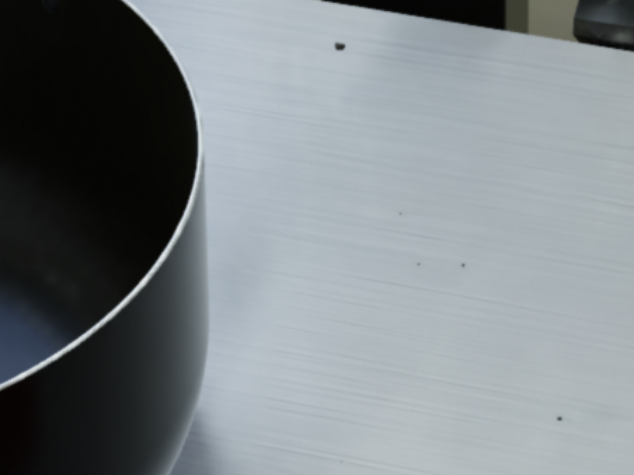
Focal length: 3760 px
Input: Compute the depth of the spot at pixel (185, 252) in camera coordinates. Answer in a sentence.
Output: From where the picture was taken, the spot at pixel (185, 252) is about 100.1 centimeters away.
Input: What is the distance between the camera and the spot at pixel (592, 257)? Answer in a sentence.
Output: In this image, the depth of the spot at pixel (592, 257) is roughly 115.0 centimeters.
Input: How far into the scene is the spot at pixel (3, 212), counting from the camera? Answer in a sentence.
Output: The distance between the camera and the spot at pixel (3, 212) comes out to 114.9 centimeters.
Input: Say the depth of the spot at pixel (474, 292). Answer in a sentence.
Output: From where the picture was taken, the spot at pixel (474, 292) is about 113.7 centimeters away.
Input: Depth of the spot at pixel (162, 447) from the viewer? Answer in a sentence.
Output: The estimated depth of the spot at pixel (162, 447) from the camera is 101.8 centimeters.
